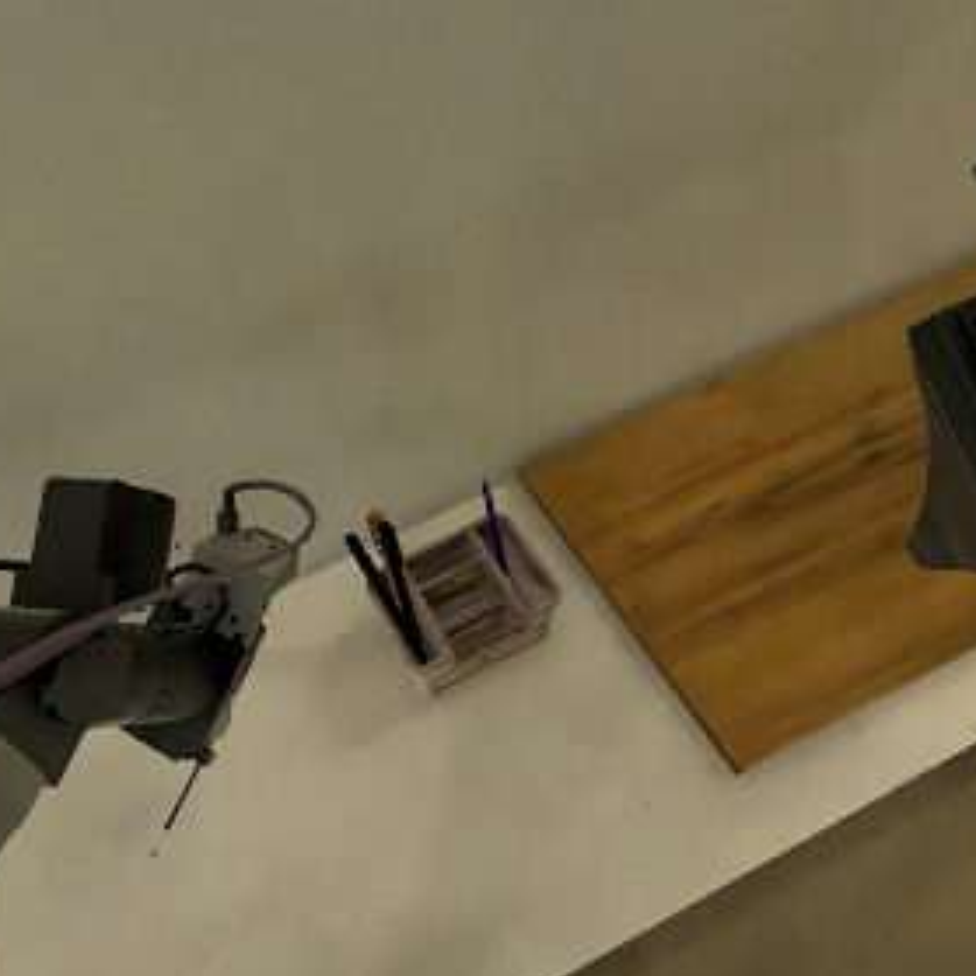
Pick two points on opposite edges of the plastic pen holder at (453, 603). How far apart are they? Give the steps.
True size ≈ 14.2 cm
Edges: (392, 639), (543, 563)
Size in pixels = sqrt((543 - 392)^2 + (639 - 563)^2) = 169 px
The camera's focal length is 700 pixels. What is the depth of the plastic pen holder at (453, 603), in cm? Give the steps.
Depth = focal length * true size / size in pixels = 700 * 14.2 / 169 = 58.8 cm
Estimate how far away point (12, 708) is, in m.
0.26
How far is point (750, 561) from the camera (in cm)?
63.0
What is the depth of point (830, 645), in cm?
58.5
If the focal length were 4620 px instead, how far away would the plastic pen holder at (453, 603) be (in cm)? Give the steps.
Depth = focal length * true size / size in pixels = 4620 * 14.2 / 169 = 388.2 cm
